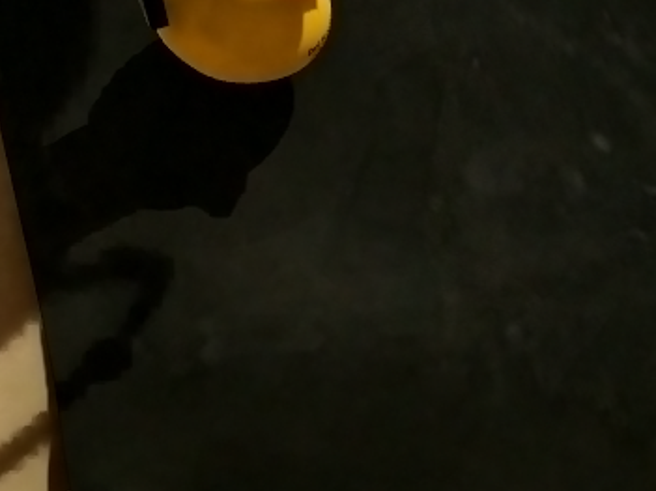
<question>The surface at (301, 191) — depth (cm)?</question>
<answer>It's 33.8 centimeters away.</answer>
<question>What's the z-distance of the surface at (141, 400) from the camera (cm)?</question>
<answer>I'd say 30.2 centimeters.</answer>
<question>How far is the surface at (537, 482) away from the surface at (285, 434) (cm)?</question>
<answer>It's about 8.1 centimeters.</answer>
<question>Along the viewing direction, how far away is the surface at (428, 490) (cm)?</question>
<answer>It's about 28.8 centimeters away.</answer>
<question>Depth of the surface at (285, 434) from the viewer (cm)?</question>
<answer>About 29.2 centimeters from the camera.</answer>
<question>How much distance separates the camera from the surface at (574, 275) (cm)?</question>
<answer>About 31.6 centimeters.</answer>
